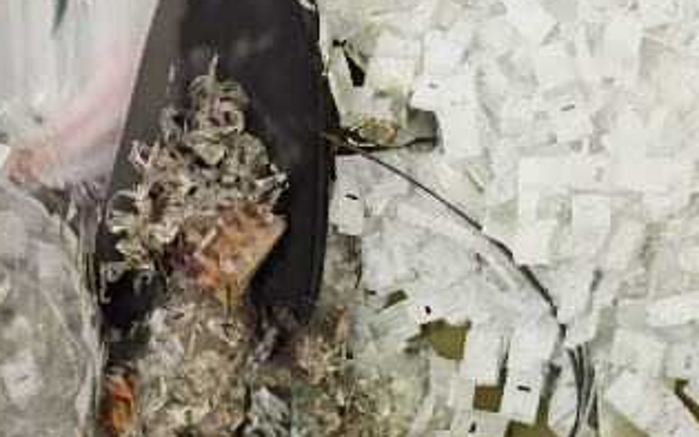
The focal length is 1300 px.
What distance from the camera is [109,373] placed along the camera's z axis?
674mm

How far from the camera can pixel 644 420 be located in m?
0.620

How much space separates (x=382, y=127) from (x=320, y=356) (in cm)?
12.9

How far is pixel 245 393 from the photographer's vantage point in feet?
2.107

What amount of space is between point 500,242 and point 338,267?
9.8 centimetres

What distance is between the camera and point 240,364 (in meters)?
0.658

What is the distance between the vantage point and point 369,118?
696mm

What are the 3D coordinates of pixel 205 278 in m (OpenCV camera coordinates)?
(-0.075, 0.031, 0.672)

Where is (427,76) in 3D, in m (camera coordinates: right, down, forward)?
(0.041, -0.075, 0.701)

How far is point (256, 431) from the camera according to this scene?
0.642 metres

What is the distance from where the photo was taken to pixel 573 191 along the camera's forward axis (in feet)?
2.189

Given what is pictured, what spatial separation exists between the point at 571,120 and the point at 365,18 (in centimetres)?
16.6

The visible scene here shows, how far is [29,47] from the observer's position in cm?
72.2

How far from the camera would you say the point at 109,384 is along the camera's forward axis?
2.261 ft

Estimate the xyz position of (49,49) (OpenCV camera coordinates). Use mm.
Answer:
(-166, -93, 719)
